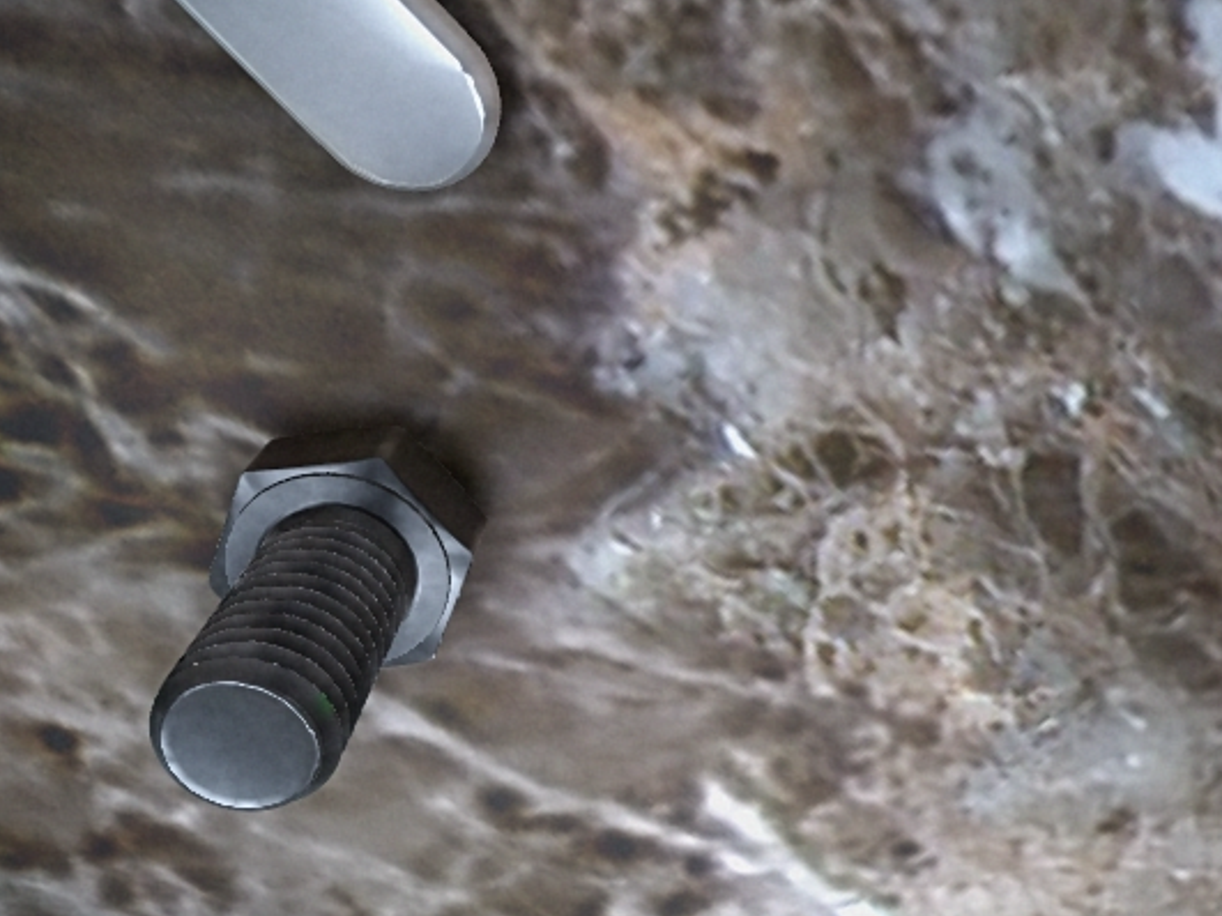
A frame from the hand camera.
1. The length of the black metal fastener near <298, 551> is what? Measure in meters. Reply in plain English.
Looks like 0.036 m.
2. Tell me the width of the black metal fastener near <298, 551> in the real world. Measure in meters. Reply in plain English.
That'd be about 0.020 m.
3. Tell me the distance from the viewpoint to the black metal fastener near <298, 551>. Measure in meters. Reply in plain English.
Looks like 0.100 m.
